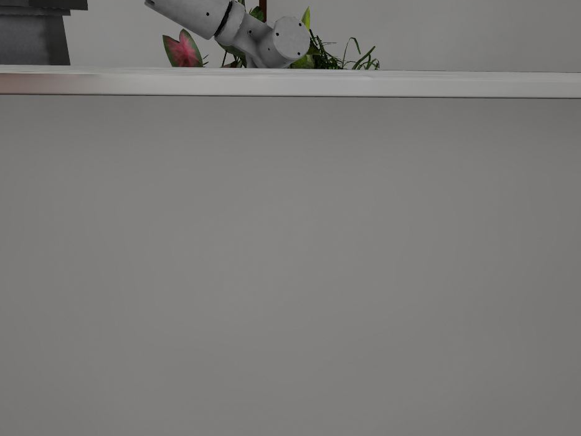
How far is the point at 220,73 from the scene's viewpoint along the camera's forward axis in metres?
0.465

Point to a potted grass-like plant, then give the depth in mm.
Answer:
(320, 63), 1300 mm

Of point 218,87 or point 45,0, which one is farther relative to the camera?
point 45,0

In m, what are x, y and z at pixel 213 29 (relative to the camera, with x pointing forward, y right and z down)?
(0.586, -0.105, -0.258)

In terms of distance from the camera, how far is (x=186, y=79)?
1.439ft

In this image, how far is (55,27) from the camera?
961mm

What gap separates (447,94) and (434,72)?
0.087 m

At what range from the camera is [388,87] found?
0.464 metres

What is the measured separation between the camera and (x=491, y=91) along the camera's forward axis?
18.80 inches

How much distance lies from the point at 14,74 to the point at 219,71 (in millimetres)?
208

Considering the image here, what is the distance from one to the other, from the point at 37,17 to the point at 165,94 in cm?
67.8

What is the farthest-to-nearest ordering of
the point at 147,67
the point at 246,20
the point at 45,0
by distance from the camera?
1. the point at 45,0
2. the point at 246,20
3. the point at 147,67

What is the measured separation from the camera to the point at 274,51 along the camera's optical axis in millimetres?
598

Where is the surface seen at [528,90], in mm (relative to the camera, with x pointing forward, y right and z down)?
(481, 261, -141)

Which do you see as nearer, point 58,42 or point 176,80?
point 176,80

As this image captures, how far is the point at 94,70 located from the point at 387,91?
32.0cm

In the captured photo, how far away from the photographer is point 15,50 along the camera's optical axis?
91.9 centimetres

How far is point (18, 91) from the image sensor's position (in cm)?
42.7
